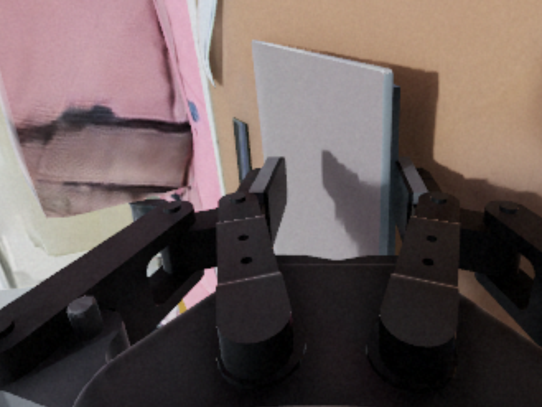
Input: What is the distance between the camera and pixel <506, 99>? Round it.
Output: ~0.10 m
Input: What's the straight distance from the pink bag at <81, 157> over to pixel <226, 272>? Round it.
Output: ~0.49 m
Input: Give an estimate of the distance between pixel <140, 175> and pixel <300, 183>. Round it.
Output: ~0.38 m
